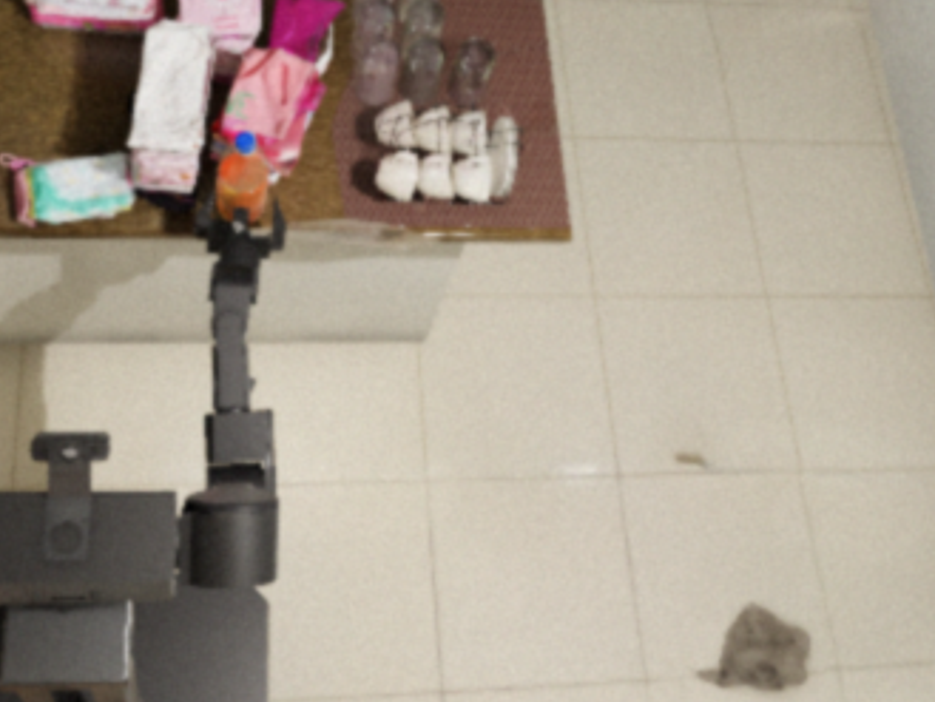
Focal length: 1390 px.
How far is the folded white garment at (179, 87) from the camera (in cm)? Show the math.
True size ≈ 10.9 cm
Edge pixels: (139, 82), (207, 91)
Size in the image = √((207 − 139)² + (91 − 82)²) = 69 px
Distance = focal length × true size / size in the image = 1390 × 10.9 / 69 = 219.6 cm
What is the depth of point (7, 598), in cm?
172.1
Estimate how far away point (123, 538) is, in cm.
170.0
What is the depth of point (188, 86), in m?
2.259
